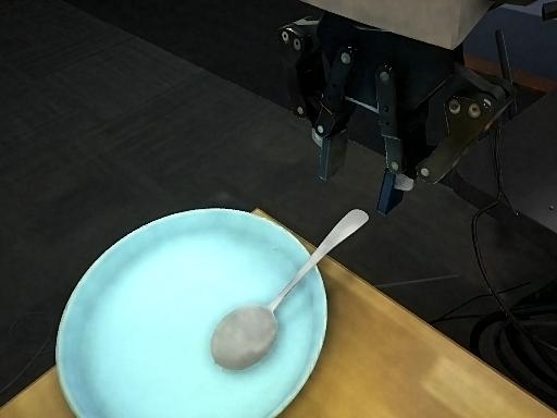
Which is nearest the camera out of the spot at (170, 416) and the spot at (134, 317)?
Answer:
The spot at (170, 416).
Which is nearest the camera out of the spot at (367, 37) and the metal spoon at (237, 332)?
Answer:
The spot at (367, 37).
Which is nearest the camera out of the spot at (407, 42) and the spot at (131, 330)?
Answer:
The spot at (407, 42).
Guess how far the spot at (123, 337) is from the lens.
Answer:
Approx. 295 millimetres.
